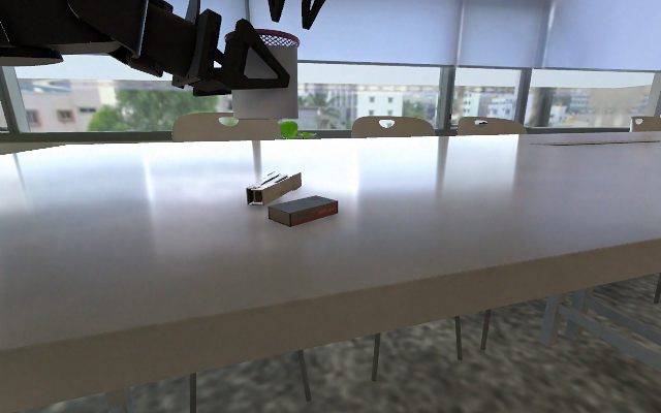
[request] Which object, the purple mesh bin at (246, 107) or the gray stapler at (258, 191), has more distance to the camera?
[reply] purple mesh bin
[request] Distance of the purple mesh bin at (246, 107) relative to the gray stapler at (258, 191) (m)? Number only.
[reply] 0.130
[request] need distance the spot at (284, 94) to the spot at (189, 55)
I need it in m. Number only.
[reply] 0.105
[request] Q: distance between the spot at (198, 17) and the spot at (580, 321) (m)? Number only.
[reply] 1.819
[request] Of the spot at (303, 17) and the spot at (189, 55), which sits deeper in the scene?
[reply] spot at (303, 17)
